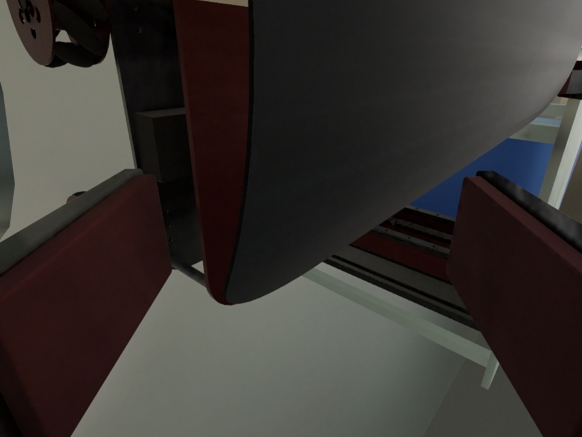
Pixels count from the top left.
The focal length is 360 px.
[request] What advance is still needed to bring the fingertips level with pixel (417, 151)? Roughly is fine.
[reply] 5 centimeters
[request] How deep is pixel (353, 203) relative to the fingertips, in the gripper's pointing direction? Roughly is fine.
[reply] 3 centimeters
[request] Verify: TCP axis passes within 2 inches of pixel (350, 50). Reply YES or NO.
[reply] YES
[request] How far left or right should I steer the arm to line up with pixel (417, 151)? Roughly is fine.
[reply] right by 4 centimeters
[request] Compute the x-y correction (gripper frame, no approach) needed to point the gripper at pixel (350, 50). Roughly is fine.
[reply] right by 1 centimeter, up by 3 centimeters
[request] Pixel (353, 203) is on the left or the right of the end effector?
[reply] right
